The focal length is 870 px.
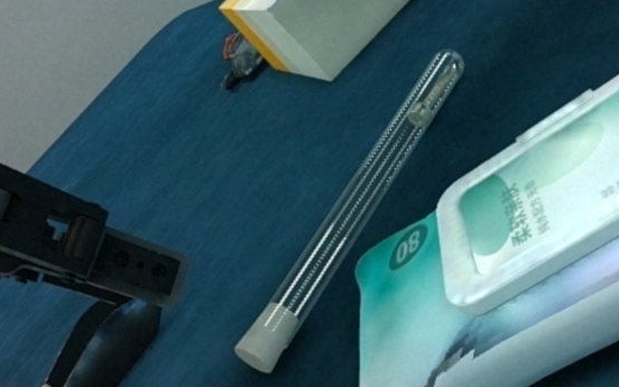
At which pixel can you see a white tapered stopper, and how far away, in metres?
(268, 352), 0.396 metres

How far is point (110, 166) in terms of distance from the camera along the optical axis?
35.75 inches

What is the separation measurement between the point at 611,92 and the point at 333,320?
17.3 cm

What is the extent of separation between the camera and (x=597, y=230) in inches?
9.44

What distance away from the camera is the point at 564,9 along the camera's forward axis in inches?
17.84

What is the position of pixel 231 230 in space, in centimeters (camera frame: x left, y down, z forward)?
(4.9, 2.3, 56.0)

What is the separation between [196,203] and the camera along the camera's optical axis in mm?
643

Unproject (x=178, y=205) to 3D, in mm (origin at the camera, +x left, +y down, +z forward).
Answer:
(98, 9, 668)

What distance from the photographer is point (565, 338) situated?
250 mm

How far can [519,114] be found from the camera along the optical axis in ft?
1.343

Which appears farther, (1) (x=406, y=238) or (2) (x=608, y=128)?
(1) (x=406, y=238)

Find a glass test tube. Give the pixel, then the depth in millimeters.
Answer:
(425,109), 460 millimeters

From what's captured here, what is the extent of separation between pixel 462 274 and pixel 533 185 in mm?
38

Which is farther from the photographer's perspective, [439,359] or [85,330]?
[85,330]

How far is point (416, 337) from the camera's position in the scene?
0.896 ft

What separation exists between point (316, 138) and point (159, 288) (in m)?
0.247

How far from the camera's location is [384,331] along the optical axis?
0.293 metres

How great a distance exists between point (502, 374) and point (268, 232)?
0.273m

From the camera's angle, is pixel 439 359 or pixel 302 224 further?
pixel 302 224
